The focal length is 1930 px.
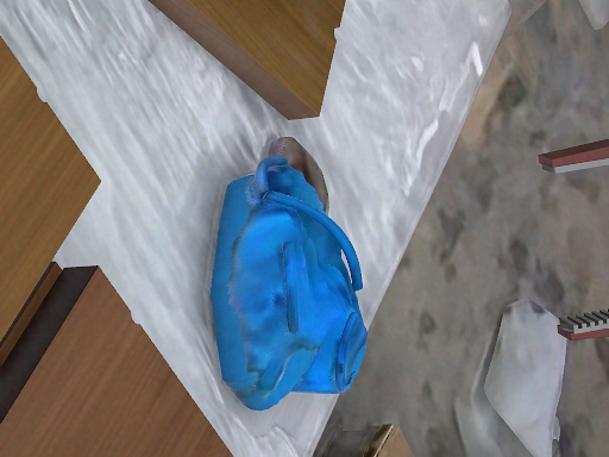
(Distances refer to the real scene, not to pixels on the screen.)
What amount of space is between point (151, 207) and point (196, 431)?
0.442 feet

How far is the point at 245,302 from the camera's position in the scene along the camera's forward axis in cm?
109.0

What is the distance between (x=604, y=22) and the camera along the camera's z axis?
2.130 m

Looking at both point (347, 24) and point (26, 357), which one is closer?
point (26, 357)

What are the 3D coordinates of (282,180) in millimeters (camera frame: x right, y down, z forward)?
(-13, -28, 1111)

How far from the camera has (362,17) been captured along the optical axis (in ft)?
4.129

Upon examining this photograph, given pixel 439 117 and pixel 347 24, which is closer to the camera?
pixel 347 24

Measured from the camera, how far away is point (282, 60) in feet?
3.738

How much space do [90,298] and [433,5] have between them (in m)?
0.467

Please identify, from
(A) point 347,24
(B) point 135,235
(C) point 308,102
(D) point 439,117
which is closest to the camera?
(B) point 135,235

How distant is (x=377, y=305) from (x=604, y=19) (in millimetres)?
959

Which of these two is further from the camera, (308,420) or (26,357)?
(308,420)

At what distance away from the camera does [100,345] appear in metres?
0.956

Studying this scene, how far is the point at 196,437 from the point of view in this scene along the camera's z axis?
1.014 m

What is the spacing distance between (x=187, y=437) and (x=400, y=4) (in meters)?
0.409

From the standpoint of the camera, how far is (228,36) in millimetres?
1098

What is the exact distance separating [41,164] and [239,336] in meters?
0.211

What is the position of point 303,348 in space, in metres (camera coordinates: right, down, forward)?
(0.000, 0.068, 1.093)

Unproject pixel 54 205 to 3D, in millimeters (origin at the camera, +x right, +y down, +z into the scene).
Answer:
(-121, -11, 935)

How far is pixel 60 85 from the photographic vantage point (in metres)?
1.017

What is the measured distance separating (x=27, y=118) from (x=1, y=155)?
0.026 m

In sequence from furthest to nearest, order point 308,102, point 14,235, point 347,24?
1. point 347,24
2. point 308,102
3. point 14,235

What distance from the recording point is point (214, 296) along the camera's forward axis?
1.103 metres
